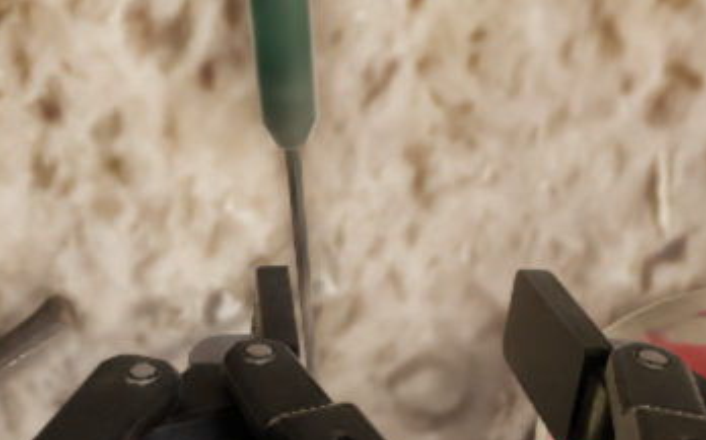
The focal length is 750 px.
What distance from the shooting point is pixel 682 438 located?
0.099 meters

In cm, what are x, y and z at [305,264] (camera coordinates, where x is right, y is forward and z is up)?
(-2.5, 36.2, -2.1)

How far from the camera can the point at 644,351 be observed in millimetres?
128

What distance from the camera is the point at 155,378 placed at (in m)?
0.109

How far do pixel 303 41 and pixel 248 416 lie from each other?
0.226m

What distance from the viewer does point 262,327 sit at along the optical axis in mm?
133

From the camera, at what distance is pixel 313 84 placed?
0.322 metres

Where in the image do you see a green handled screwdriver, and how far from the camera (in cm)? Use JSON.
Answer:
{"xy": [274, 21], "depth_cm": 30.1}

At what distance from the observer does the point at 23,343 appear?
36.4cm

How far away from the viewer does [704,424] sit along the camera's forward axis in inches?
4.03

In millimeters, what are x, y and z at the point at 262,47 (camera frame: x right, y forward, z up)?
(-38, 308, 70)

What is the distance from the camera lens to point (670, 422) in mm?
102
